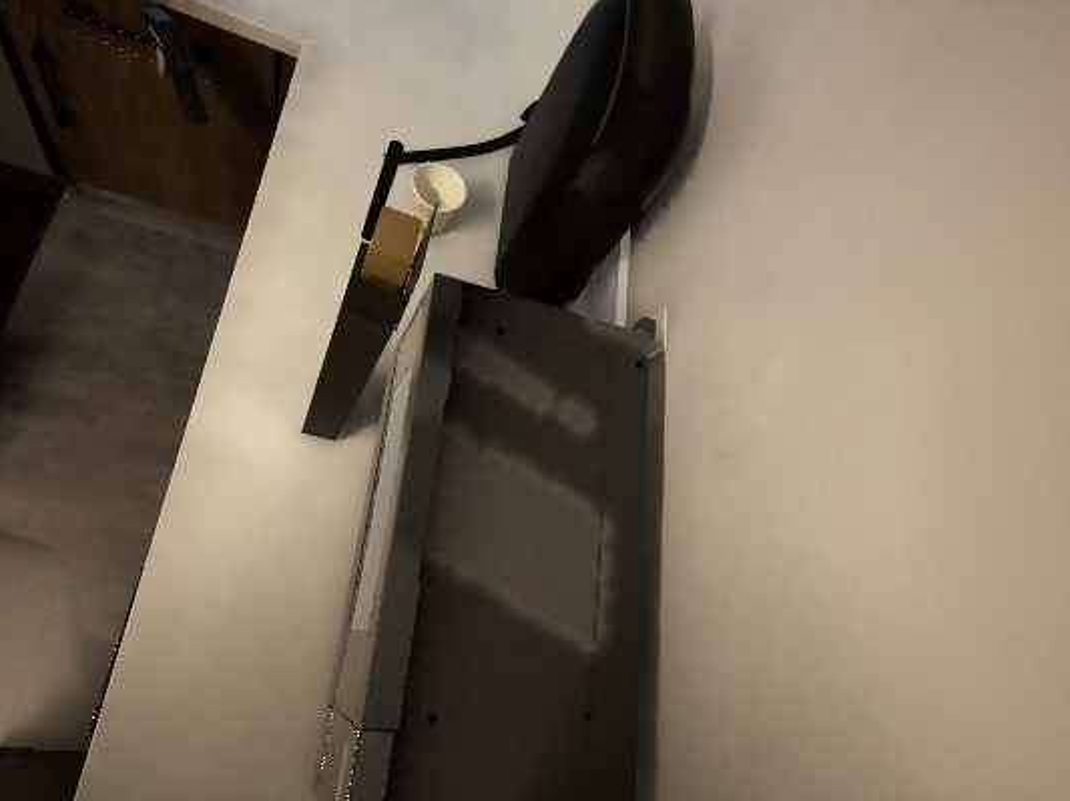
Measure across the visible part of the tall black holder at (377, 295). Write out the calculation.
True size: about 5.5 cm
Edges: (347, 286), (407, 304)
Size in pixels = sqrt((407 - 347)^2 + (304 - 286)^2) = 63 px
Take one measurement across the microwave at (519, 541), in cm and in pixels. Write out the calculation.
True size: about 37.7 cm
Edges: (357, 536), (644, 545)
Size in pixels = sqrt((644 - 357)^2 + (545 - 536)^2) = 287 px
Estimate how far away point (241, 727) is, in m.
0.83
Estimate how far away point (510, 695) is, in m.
0.69
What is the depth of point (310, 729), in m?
0.86
